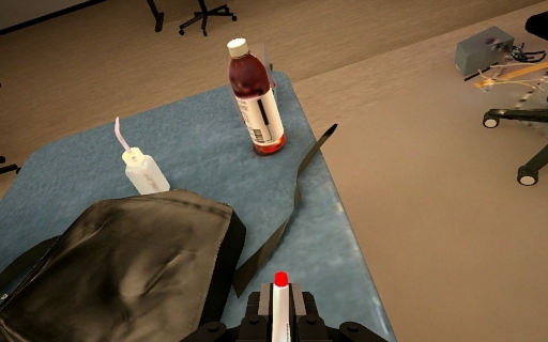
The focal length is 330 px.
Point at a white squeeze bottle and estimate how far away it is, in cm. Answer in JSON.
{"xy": [141, 180], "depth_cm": 57.8}
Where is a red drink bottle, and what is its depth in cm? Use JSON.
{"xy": [252, 106], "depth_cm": 56.8}
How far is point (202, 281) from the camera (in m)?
0.41
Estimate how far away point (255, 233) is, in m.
0.52
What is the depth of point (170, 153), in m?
0.72
